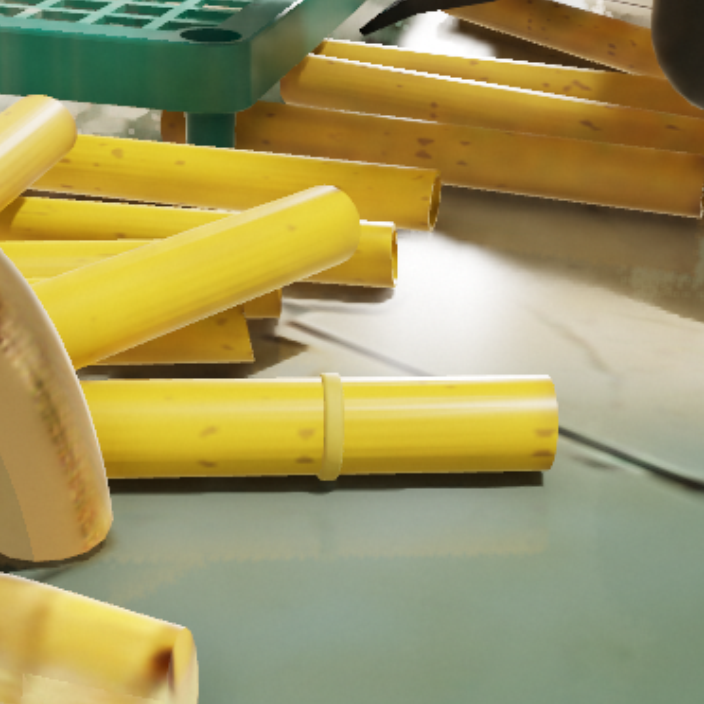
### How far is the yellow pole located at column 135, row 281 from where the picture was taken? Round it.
Roughly 33 cm

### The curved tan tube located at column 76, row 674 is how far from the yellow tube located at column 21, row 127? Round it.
Roughly 22 cm

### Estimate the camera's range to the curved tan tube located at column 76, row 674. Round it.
Roughly 25 cm

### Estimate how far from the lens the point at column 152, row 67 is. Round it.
Roughly 51 cm

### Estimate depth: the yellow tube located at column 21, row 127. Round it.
Roughly 43 cm

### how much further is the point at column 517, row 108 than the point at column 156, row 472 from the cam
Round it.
Roughly 23 cm

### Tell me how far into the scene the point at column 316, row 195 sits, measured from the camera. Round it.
Roughly 38 cm

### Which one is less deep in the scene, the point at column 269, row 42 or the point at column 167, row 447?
The point at column 167, row 447

